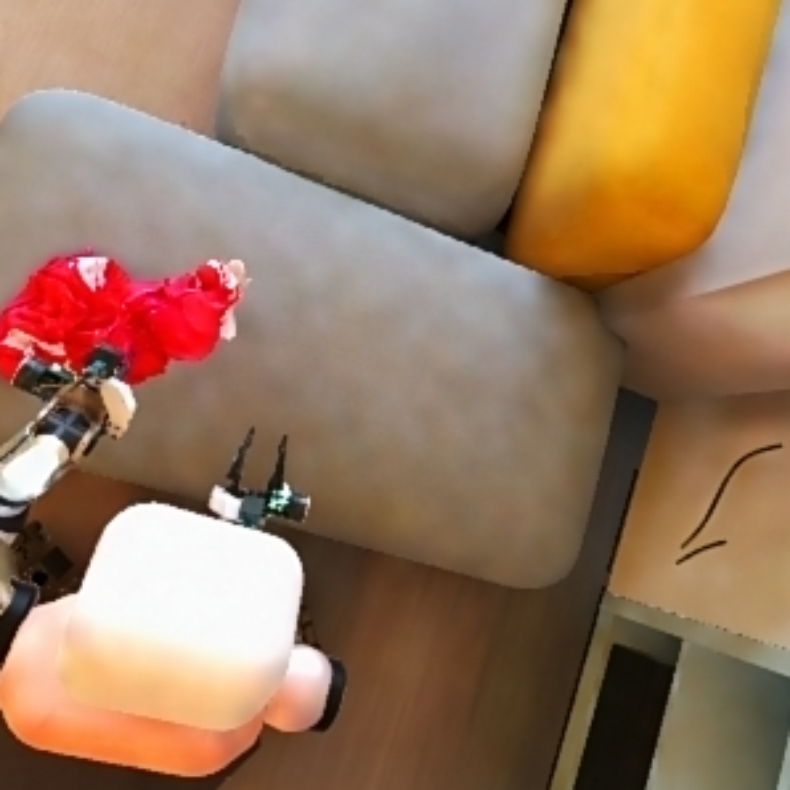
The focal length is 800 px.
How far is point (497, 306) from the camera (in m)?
1.479
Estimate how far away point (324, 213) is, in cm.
140.1
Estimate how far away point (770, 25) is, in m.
1.390
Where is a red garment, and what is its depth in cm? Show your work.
Location: (157, 319)
Edges: (161, 284), (190, 360)
Apparent size = √((190 − 161)² + (360 − 284)²) = 81 px
True size ≈ 10.9 cm
Distance from the camera = focal length × true size ÷ apparent size = 800 × 10.9 ÷ 81 = 107.7 cm
